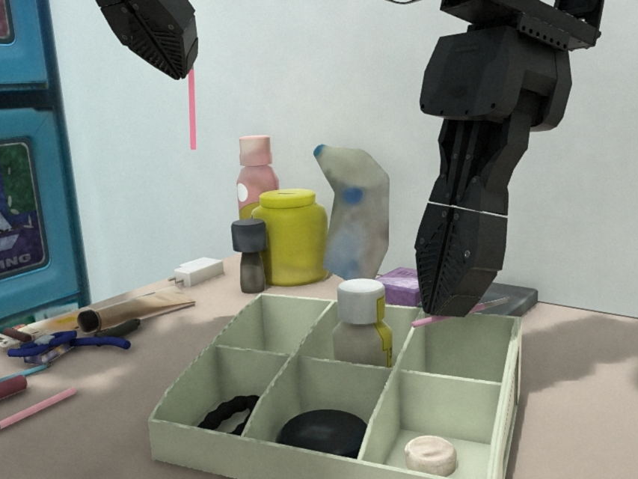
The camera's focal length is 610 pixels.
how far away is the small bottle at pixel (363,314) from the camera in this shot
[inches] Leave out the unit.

17.6

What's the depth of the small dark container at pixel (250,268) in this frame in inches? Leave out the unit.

28.9

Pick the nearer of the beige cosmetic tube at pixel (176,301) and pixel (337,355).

pixel (337,355)

